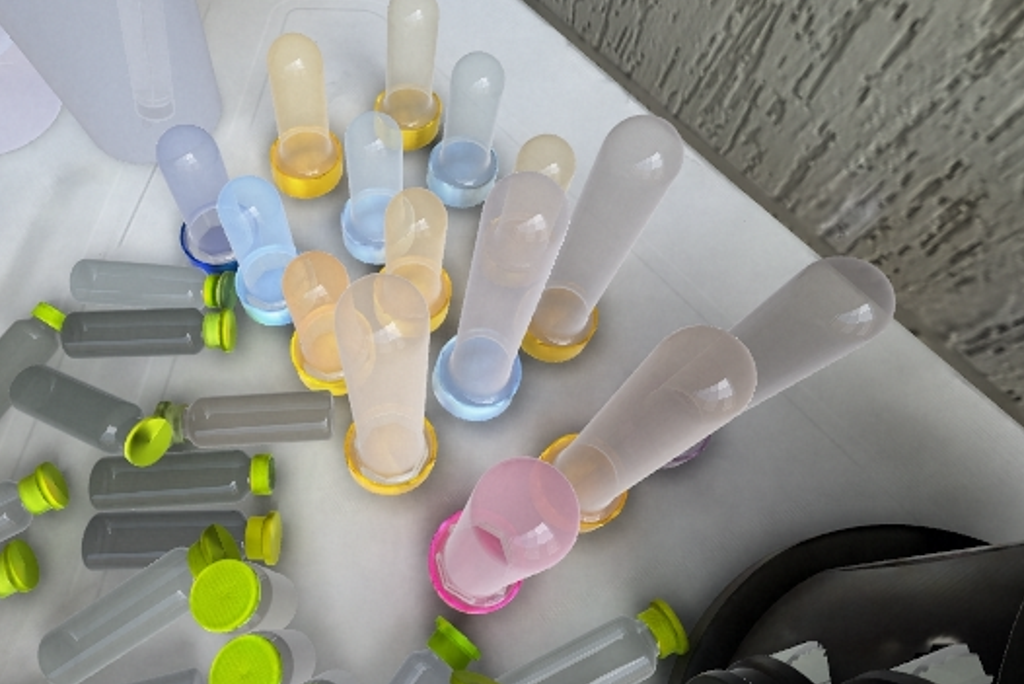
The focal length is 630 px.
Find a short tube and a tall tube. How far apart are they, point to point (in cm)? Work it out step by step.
Short tube: at (300, 59), depth ≈ 23.1 cm
Tall tube: at (374, 369), depth ≈ 13.5 cm
Difference in the image plane ≈ 10.8 cm
Depth difference = 23.1 − 13.5 = 9.6 cm
Distance = √(difference in the image plane² + depth difference²) = √(10.8² + 9.6²) = 14.4 cm
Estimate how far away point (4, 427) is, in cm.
24.2
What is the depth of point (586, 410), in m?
0.252
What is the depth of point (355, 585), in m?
0.220
